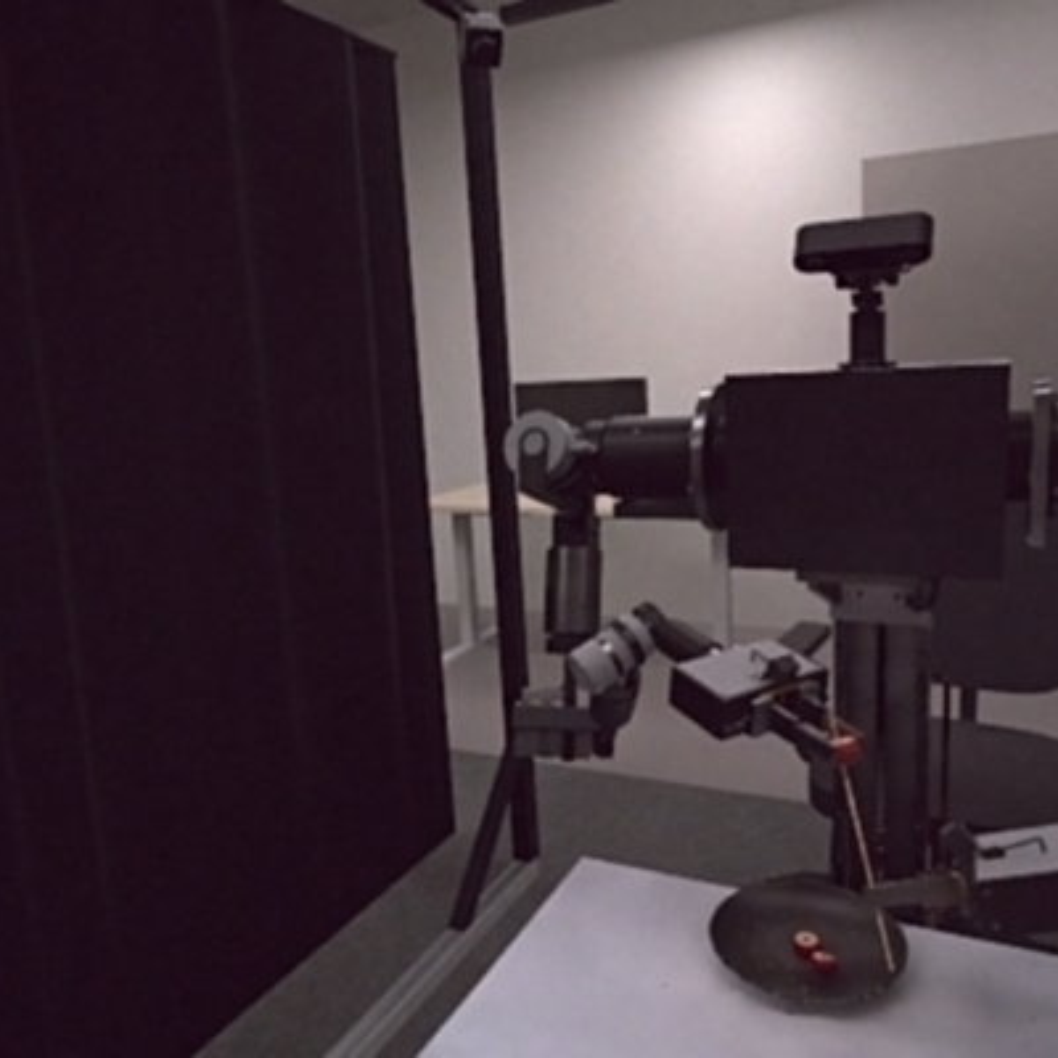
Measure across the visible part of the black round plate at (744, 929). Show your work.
Real size ≈ 20.7 cm
Edge pixels: (712, 941), (907, 941)
Size in the image = 907 - 712 = 195 px
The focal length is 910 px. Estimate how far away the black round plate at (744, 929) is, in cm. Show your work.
Distance from the camera = focal length * real size / size in the image = 910 * 20.7 / 195 = 96.6 cm
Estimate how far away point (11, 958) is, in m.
1.377
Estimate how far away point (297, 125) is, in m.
1.905
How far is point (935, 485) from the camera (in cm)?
107.7
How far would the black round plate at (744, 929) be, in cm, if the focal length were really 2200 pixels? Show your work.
Distance from the camera = focal length * real size / size in the image = 2200 * 20.7 / 195 = 233.5 cm
